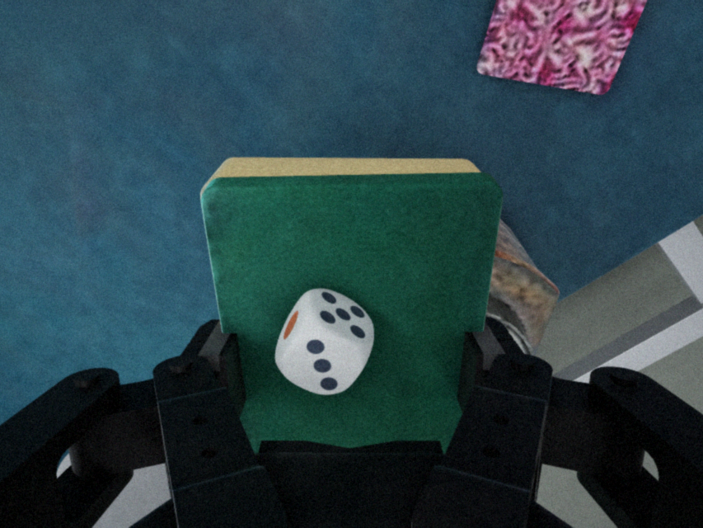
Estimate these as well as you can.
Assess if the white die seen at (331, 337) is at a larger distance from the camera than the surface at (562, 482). no
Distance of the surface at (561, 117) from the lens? ~231 millimeters
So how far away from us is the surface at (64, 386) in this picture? ~104 millimeters
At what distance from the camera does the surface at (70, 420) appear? ~93 millimeters
